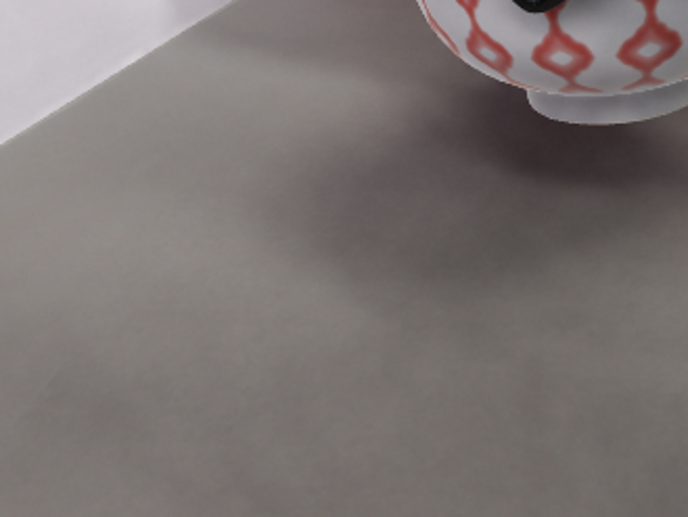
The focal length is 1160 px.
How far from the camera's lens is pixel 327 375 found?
309 millimetres

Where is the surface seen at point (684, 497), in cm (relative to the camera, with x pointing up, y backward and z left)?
(-5.0, -25.7, -7.2)

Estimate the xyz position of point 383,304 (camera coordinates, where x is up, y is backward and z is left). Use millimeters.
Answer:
(-13, -329, -11)

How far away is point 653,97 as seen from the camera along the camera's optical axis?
31.0cm

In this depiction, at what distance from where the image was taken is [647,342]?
29.7cm

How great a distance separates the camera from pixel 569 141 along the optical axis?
0.379 m

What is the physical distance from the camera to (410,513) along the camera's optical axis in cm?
26.7

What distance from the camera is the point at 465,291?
1.070 feet

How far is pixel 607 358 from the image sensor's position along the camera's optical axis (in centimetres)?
29.5

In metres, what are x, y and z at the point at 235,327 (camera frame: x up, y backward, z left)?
(-0.019, -0.333, 0.031)

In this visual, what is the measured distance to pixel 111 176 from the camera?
1.371 ft

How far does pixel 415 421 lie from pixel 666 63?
107mm

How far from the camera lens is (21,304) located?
36.2 centimetres
